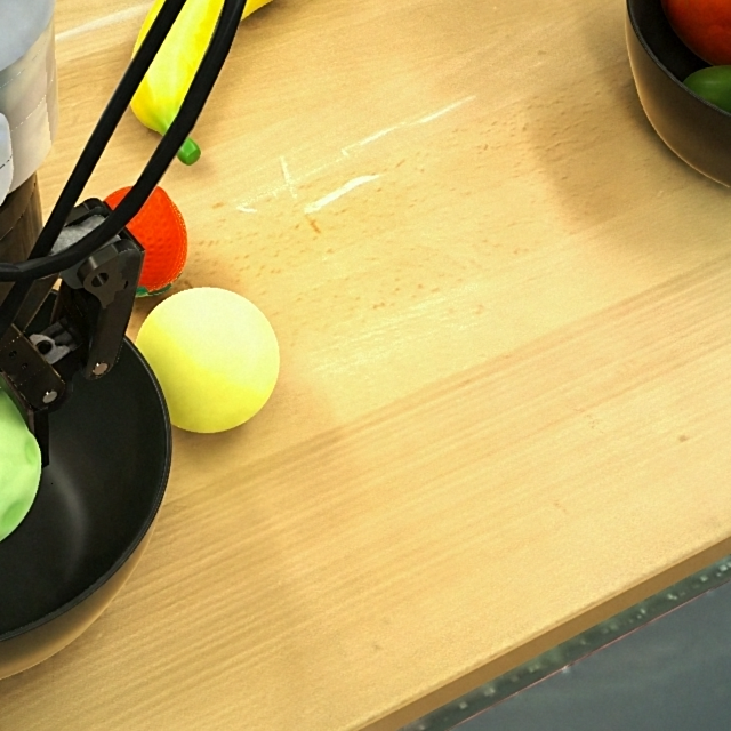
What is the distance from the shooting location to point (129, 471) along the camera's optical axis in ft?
2.266

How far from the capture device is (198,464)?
72.6 centimetres

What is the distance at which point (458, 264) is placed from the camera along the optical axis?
802mm

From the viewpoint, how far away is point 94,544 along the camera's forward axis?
69.0cm

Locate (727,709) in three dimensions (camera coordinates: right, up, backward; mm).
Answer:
(176, -168, -870)

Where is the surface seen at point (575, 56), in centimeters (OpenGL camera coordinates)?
(10.5, 15.5, -89.4)

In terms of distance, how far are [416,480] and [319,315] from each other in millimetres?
95

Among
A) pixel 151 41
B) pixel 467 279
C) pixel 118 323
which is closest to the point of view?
pixel 151 41

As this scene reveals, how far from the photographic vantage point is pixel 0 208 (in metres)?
0.494

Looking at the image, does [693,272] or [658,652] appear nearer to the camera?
[658,652]

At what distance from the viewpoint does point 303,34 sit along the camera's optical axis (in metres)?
0.892

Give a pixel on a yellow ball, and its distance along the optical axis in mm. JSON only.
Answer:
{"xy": [229, 336], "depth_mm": 697}

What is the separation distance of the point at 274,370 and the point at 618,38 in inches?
11.93

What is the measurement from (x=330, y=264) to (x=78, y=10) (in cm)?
20.8

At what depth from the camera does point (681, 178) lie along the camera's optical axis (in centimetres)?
84.5

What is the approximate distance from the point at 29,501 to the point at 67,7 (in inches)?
14.15

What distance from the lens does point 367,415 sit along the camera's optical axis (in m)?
0.747

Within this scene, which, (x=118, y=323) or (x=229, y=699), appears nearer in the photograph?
(x=118, y=323)
